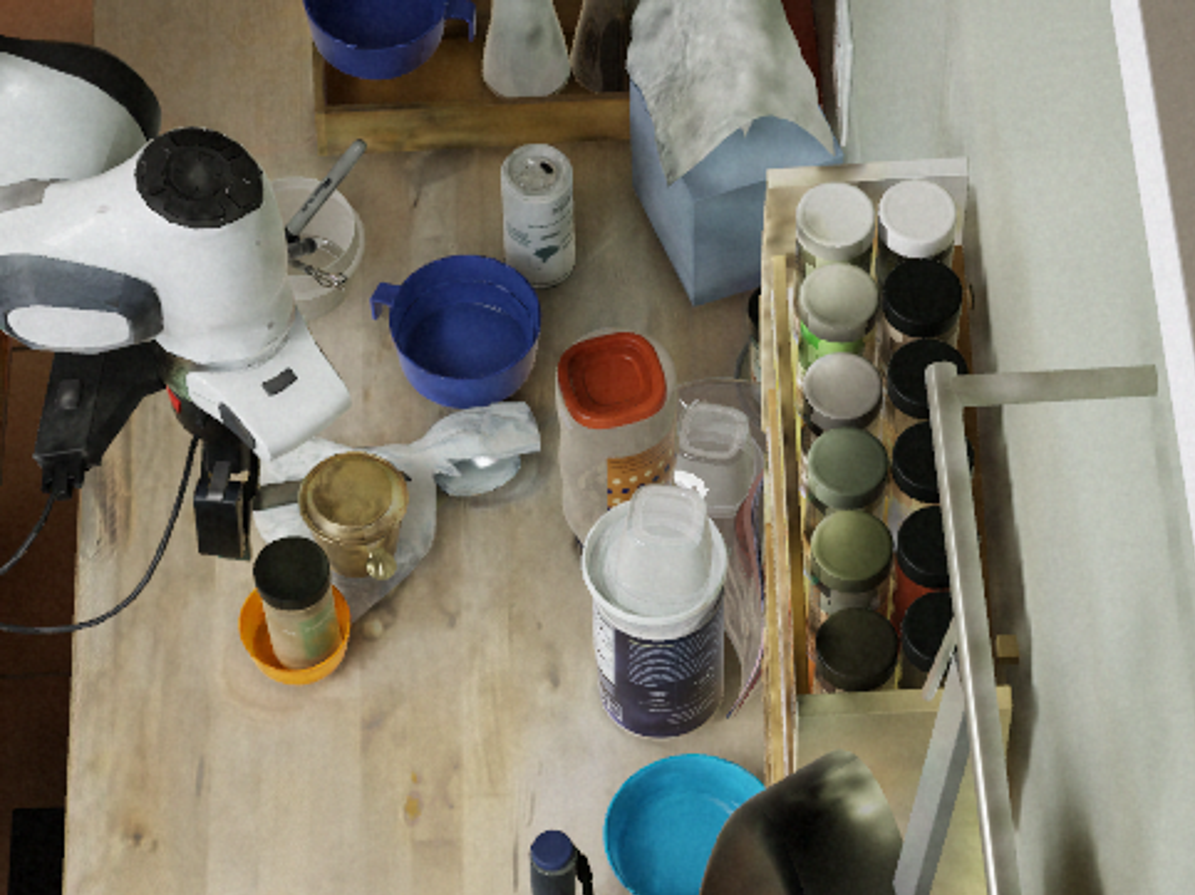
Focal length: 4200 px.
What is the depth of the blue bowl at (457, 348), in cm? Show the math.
Actual span ≈ 11.1 cm
Opposite edges: (434, 260), (496, 403)
Span in pixels = √((496 - 434)² + (403 - 260)²) = 156 px
Depth = focal length · actual span / span in pixels = 4200 · 11.1 / 156 = 298.8 cm
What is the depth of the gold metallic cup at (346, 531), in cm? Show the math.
Actual span ≈ 8.7 cm
Opposite edges: (338, 575), (361, 451)
Span in pixels = √((361 - 338)² + (575 - 451)²) = 126 px
Depth = focal length · actual span / span in pixels = 4200 · 8.7 / 126 = 290.0 cm
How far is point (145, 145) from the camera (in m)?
2.42
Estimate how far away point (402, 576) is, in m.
2.85
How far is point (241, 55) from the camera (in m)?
3.09
